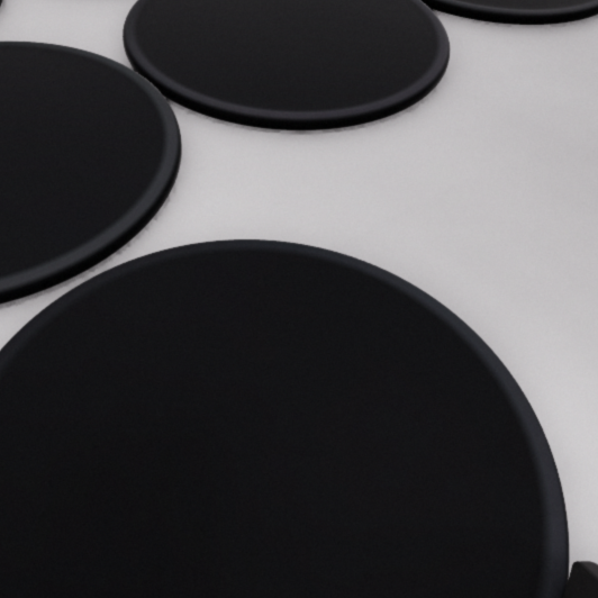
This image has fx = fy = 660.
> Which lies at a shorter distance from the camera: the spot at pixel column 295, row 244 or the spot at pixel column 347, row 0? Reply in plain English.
The spot at pixel column 295, row 244 sits closer.
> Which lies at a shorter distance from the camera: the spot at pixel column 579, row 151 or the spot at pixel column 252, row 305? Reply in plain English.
The spot at pixel column 252, row 305 sits closer.
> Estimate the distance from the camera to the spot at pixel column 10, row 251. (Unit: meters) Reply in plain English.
Close to 0.149 metres.
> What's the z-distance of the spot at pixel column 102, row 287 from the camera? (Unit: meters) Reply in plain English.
I'd estimate 0.144 metres.
